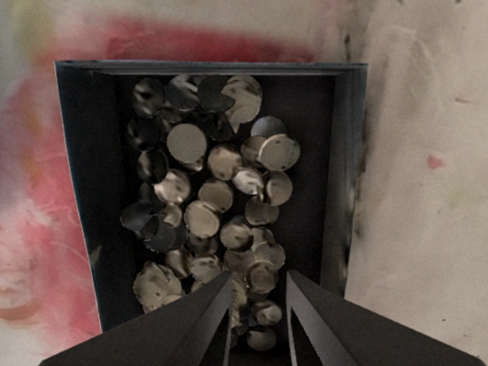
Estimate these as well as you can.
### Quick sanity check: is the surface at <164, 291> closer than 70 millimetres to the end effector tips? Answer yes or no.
Yes

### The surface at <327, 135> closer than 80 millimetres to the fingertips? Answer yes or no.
Yes

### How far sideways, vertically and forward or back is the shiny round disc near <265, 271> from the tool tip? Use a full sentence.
The TCP reaches the shiny round disc near <265, 271> after a tool-frame translation of 2 millimetres to the right, 2 millimetres up and 5 millimetres forward.

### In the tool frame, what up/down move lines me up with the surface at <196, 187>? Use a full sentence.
The up/down move of the end effector in its own frame that lines it up with the surface at <196, 187> is 36 millimetres up.

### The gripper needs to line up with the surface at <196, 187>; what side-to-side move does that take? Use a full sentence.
The horizontal offset in the image from the tool tip to the surface at <196, 187> is 25 millimetres to the left.

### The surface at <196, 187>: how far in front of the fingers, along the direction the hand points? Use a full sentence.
To be level with the surface at <196, 187>, the gripper must still advance 11 millimetres.

